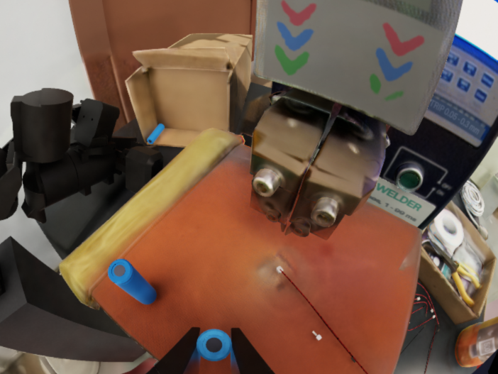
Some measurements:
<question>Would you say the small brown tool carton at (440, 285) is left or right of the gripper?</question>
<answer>right</answer>
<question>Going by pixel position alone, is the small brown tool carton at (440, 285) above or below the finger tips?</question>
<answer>above</answer>
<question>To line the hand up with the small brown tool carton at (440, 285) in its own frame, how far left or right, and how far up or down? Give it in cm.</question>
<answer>right 29.3, down 8.0</answer>
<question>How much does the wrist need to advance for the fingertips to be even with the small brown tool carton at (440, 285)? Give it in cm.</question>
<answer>9.2</answer>
